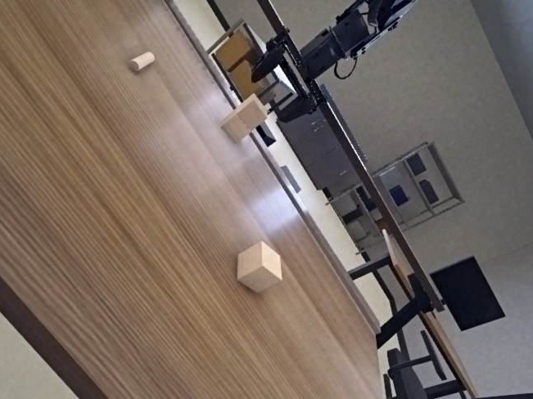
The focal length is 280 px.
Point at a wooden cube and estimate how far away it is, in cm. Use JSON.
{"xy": [251, 119], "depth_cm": 37.4}
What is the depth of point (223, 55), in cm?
161.4
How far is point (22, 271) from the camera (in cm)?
11.8
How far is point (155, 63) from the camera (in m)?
0.31
